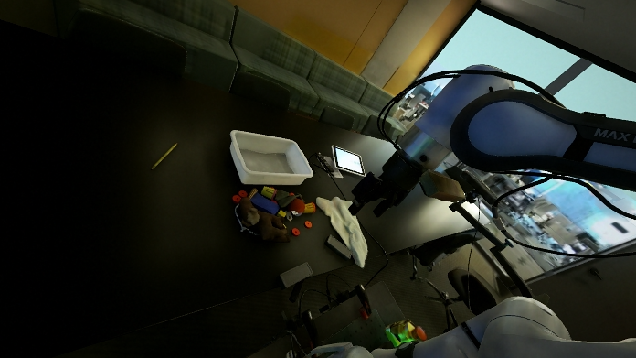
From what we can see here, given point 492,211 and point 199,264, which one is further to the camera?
point 199,264

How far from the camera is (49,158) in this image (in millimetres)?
628

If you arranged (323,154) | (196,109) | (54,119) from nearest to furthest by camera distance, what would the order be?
(54,119), (196,109), (323,154)

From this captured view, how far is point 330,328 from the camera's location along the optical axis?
599 mm

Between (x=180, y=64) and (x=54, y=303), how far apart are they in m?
1.196

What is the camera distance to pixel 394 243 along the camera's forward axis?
1.230m

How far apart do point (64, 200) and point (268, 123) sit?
0.987 m

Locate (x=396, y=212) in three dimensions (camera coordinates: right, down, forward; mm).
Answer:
(546, 240, 1493)

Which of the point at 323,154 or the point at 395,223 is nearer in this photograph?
the point at 395,223

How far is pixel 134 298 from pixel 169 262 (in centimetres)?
10.5

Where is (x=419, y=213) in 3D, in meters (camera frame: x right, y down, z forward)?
(0.808, 0.279, 1.691)

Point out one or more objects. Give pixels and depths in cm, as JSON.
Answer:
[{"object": "brown plush toy", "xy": [275, 236], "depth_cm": 79.5}, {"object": "white plastic bin", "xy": [250, 166], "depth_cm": 103.7}, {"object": "white cloth", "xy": [358, 247], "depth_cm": 97.6}]

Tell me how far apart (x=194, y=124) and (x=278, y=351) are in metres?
0.980

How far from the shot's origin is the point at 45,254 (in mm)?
491

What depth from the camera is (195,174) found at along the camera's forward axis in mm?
845

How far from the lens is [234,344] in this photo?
1.127 meters

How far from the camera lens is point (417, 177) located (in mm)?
407

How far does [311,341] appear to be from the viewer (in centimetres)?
53.2
